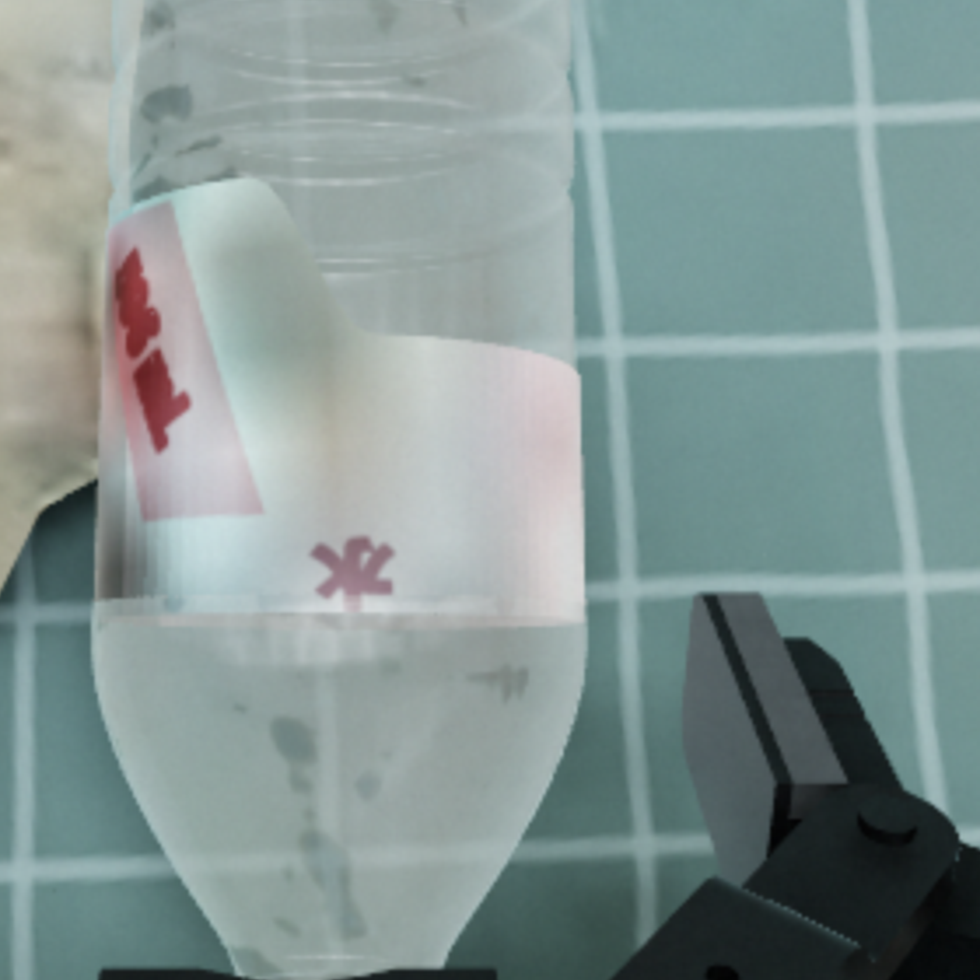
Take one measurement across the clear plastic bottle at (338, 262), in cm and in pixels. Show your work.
True size: about 6.1 cm
Endpoints: (105, 262), (574, 262)
Size in the image = 574 - 105 = 469 px
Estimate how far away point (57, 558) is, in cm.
25.0
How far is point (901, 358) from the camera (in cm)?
25.4
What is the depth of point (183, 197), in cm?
19.8
